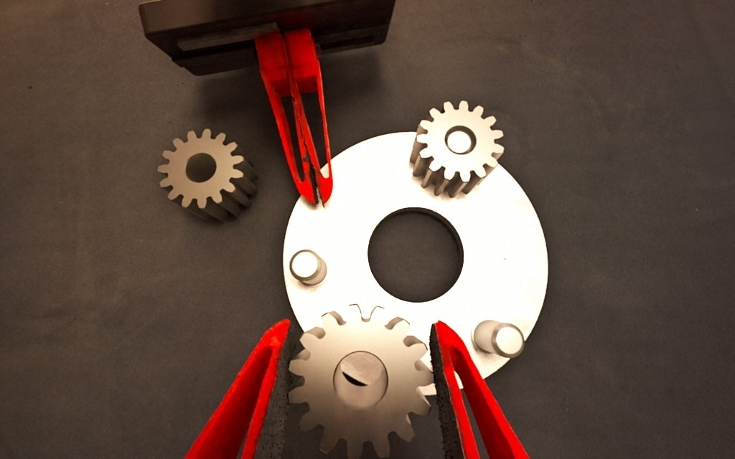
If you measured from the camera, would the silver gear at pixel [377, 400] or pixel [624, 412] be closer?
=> the silver gear at pixel [377, 400]
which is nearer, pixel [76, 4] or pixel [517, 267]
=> pixel [517, 267]
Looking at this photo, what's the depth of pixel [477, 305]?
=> around 173 mm
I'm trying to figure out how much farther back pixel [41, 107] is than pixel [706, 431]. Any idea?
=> around 33 mm
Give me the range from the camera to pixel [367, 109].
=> around 205 mm
